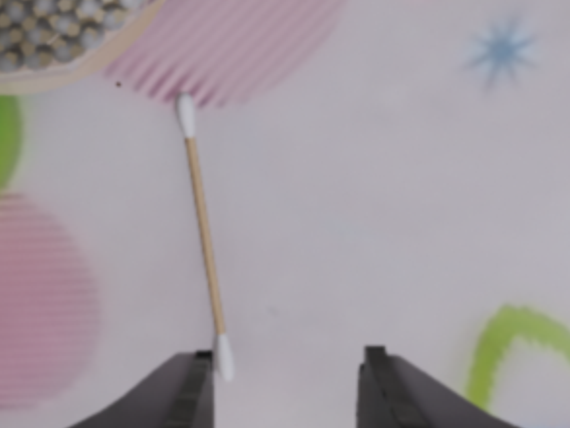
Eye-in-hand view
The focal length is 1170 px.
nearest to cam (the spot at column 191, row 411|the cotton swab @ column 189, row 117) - The spot at column 191, row 411.
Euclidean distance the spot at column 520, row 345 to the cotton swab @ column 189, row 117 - 9 cm.
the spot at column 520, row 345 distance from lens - 26 cm.
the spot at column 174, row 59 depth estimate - 25 cm.
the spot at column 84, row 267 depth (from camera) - 26 cm.
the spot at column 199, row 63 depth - 25 cm.
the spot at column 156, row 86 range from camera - 25 cm.
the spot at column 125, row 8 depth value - 18 cm.
